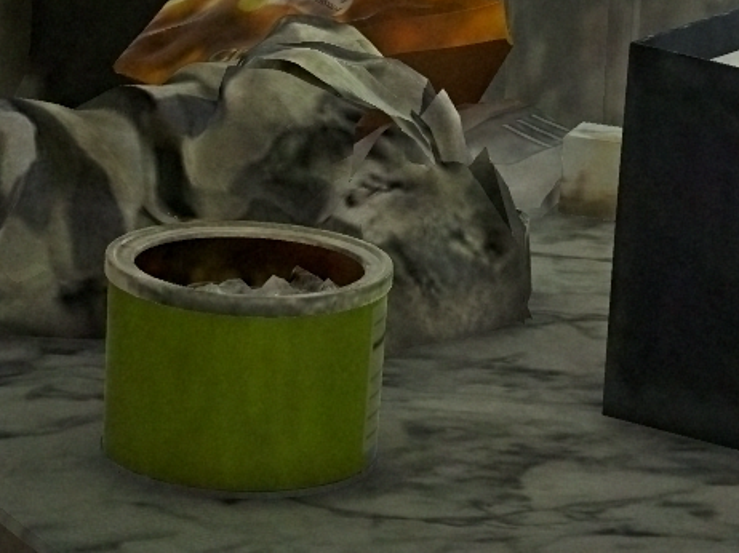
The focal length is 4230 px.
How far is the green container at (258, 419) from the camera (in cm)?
123.7
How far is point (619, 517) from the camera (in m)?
1.25
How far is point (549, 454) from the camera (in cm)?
130.5
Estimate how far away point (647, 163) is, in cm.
132.5
